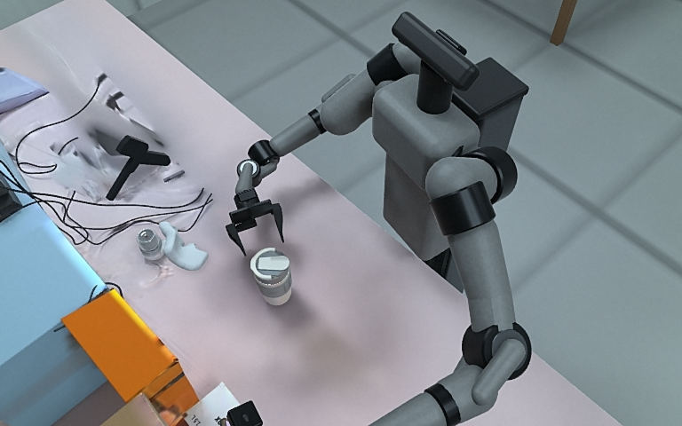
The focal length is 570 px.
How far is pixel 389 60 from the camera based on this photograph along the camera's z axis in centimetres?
106.7

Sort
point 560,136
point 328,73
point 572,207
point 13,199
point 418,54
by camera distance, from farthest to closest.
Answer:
point 328,73 → point 560,136 → point 572,207 → point 13,199 → point 418,54

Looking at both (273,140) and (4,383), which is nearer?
(4,383)

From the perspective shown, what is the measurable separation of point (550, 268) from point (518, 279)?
13.9 cm

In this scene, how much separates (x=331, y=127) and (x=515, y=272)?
1.331 metres

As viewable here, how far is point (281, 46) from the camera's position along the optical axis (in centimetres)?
304.8

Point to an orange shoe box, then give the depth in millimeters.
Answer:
[122, 335], 999 millimeters

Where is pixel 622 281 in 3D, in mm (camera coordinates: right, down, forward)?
(1074, 263, 2171)

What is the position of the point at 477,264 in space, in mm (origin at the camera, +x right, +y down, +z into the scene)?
(204, 78, 851)

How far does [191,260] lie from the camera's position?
138.7cm

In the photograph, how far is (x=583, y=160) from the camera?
8.287 feet

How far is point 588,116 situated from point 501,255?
2.103 metres

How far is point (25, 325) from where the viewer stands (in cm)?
102.7

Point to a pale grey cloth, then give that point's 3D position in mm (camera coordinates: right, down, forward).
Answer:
(184, 255), at (-384, 103, 1392)

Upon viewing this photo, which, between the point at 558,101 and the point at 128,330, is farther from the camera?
the point at 558,101

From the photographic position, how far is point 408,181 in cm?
113.5

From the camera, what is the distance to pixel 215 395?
112.5 cm

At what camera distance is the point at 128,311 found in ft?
3.362

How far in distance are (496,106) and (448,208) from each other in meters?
0.283
